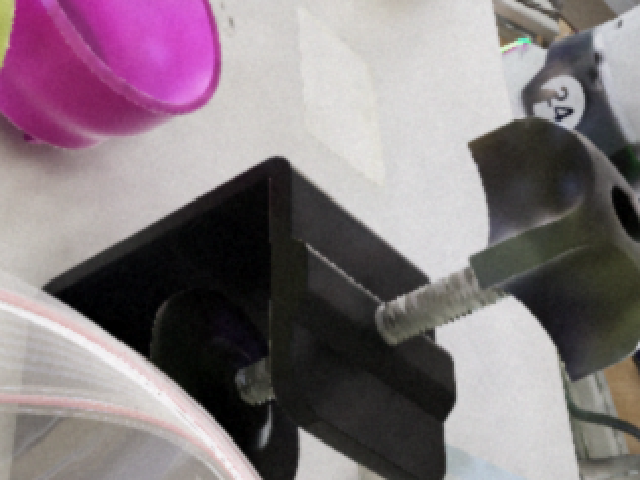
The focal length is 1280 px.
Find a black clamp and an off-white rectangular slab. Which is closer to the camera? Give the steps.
Black clamp: at (349, 314), depth ≈ 22.3 cm
Off-white rectangular slab: at (343, 108), depth ≈ 40.9 cm
Compare the depths: 22.3 < 40.9
Closer: black clamp
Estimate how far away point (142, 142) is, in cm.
31.8
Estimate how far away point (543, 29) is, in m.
1.25
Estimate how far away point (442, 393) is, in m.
0.24
